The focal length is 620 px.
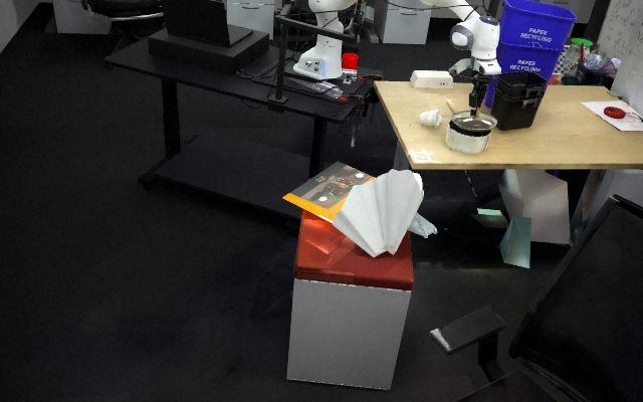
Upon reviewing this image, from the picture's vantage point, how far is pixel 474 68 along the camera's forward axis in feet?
7.244

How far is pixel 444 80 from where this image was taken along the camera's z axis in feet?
9.268

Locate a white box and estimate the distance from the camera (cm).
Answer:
(427, 80), 281.3 cm

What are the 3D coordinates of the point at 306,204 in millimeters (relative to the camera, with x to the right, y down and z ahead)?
(-53, 13, 2244)

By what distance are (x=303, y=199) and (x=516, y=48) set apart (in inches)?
43.08

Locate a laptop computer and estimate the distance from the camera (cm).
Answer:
(202, 24), 283.0 cm

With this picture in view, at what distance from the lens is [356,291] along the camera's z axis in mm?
2045

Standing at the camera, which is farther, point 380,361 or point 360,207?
point 380,361

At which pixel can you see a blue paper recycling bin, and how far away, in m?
(526, 21), 2.473 m

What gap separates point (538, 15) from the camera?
2454 mm

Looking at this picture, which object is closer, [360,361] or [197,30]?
[360,361]

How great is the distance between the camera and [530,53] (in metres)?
2.534

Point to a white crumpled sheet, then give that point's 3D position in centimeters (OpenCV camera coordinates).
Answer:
(381, 203), at (19.9, 0.8, 204.9)

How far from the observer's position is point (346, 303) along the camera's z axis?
2.076 meters

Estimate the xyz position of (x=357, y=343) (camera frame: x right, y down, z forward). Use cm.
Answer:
(12.6, 50.3, 218.1)

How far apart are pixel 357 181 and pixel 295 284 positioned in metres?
0.543

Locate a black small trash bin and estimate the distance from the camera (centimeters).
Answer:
[533,87], 240.7 centimeters

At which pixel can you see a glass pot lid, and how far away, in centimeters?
(477, 123), 229.7 centimeters

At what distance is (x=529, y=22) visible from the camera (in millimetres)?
2474

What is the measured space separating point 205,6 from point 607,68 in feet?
6.900

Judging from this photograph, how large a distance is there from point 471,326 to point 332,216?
2.107 feet

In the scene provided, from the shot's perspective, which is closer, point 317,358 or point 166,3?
point 317,358

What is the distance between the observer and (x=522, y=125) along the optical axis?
2.536 meters
